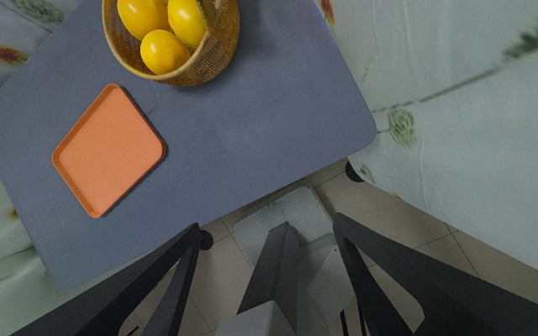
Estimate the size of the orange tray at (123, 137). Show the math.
Actual size ≈ 21.4 cm
Edges: (77, 121), (136, 182)
Apparent size = √((136 - 77)² + (182 - 121)²) = 85 px
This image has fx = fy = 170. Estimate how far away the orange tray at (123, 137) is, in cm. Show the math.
Depth = focal length × actual size / apparent size = 170 × 21.4 / 85 = 42.8 cm
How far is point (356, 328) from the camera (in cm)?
111.2
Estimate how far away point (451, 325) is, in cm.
4.4
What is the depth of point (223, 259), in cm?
125.0
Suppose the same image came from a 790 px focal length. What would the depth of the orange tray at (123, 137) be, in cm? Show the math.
Depth = focal length × actual size / apparent size = 790 × 21.4 / 85 = 198.9 cm
